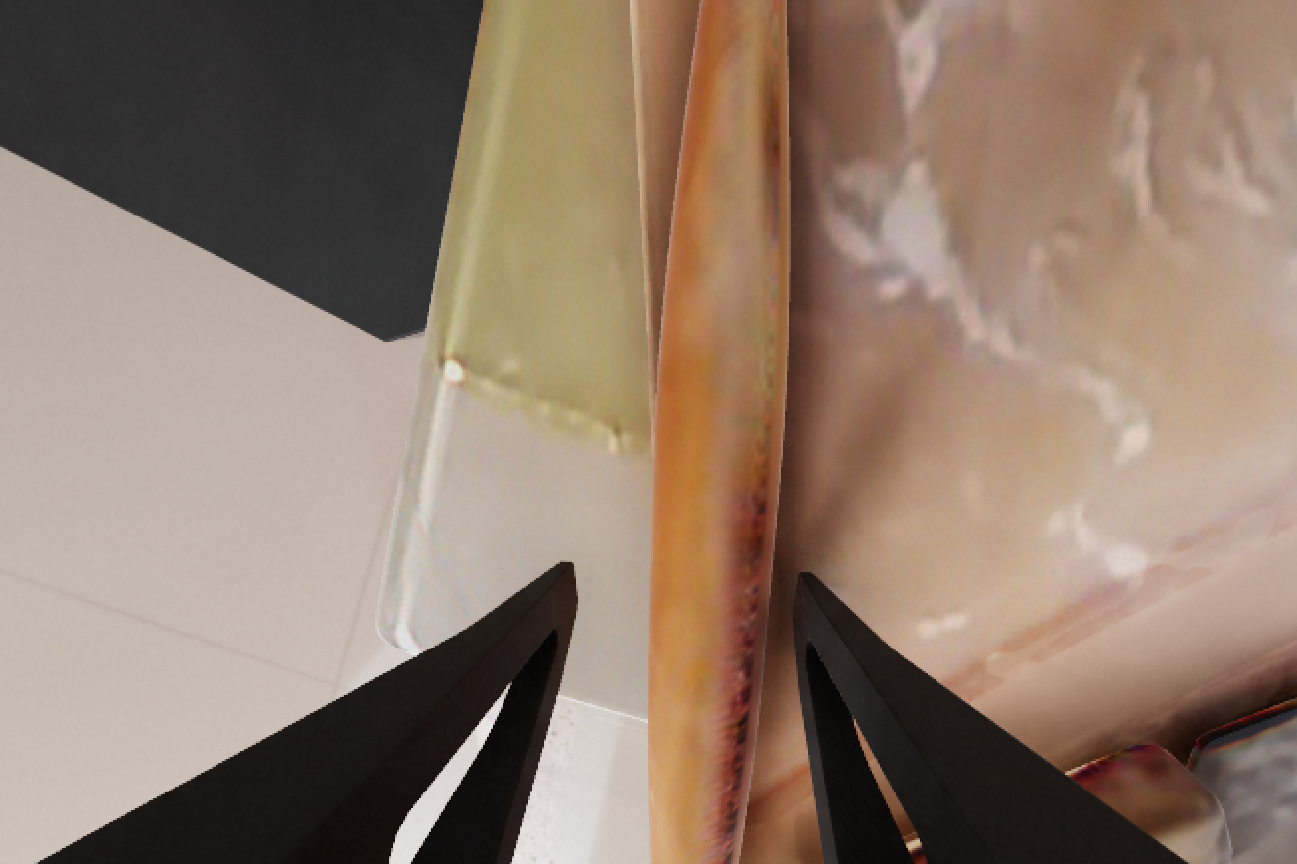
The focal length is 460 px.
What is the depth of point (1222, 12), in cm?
7.8
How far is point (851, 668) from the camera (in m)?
0.072
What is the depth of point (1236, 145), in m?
0.084
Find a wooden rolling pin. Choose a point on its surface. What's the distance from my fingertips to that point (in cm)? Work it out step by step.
Where the fingertips would meet: at (685, 592), depth ≈ 10.9 cm
Wooden rolling pin: at (688, 793), depth ≈ 10.3 cm
Forward = object depth - fingertip depth = 10.3 - 10.9 = -0.6 cm
Right of the fingertips ≈ 0.1 cm
Down from the fingertips ≈ 4.4 cm
Straight-line distance = sqrt(forward^2 + right^2 + down^2) = sqrt((-0.6)^2 + 0.1^2 + 4.4^2) = 4.4 cm
